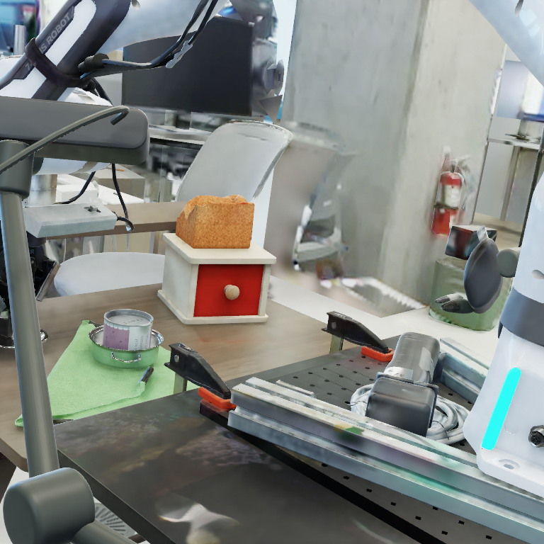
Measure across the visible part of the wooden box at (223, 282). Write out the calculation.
Real size ≈ 18.5 cm
Opposite edges: (162, 277), (268, 287)
Apparent size = √((268 − 162)² + (287 − 277)²) = 106 px
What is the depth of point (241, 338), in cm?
121.9
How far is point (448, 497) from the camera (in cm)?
65.6
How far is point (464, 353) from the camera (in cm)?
93.4
